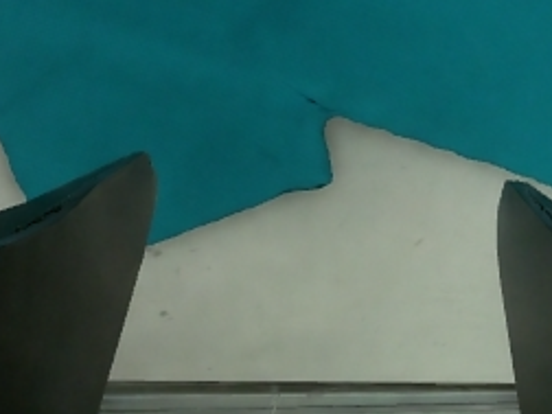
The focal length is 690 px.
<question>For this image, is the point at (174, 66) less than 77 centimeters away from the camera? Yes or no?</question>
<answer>Yes</answer>
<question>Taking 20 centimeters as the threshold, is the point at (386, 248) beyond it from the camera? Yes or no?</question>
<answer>Yes</answer>
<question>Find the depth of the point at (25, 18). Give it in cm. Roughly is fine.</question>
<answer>Around 30 centimeters</answer>
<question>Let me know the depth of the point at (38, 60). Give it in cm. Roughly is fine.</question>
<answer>Around 31 centimeters</answer>
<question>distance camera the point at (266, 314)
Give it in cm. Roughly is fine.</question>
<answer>Around 42 centimeters</answer>
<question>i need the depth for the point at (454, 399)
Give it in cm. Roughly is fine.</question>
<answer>Around 51 centimeters</answer>
